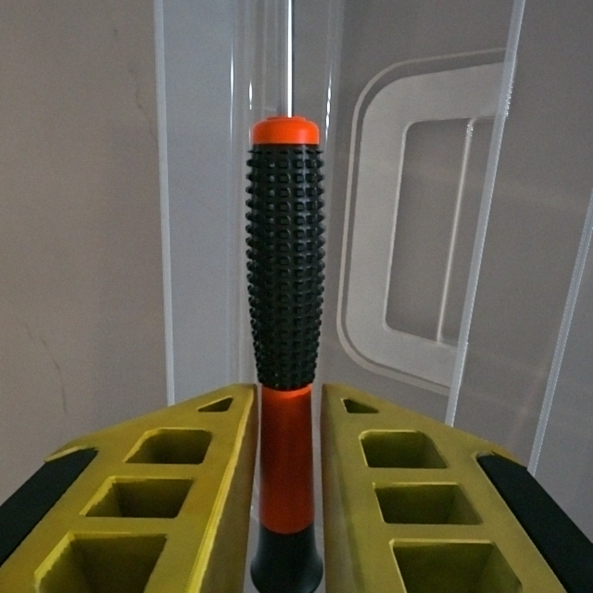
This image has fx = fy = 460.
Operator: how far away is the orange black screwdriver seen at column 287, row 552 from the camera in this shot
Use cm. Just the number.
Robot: 9.4
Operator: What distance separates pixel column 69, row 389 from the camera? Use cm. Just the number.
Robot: 32.4
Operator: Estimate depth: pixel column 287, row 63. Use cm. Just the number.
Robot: 7.2
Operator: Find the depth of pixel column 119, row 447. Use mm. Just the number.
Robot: 66
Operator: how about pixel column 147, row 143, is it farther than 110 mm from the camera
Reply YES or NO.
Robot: YES
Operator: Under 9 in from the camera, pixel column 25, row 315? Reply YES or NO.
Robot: NO
